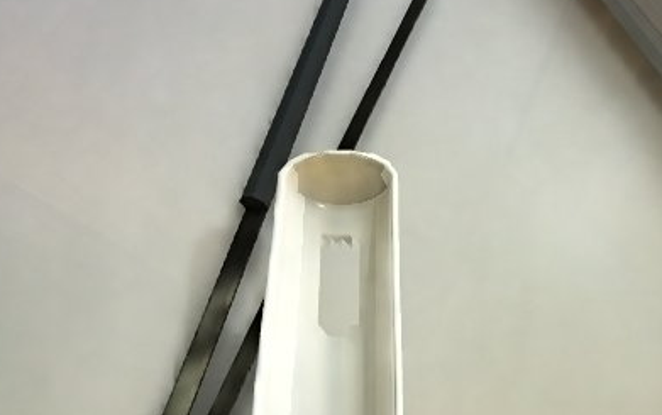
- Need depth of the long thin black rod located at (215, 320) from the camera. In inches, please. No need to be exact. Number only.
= 9
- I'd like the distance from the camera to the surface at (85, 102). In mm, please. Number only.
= 304
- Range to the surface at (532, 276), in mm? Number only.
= 227
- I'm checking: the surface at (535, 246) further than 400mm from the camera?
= No
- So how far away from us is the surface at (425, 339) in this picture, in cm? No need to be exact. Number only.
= 21
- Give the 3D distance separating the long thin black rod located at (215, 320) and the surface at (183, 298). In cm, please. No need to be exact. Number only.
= 2
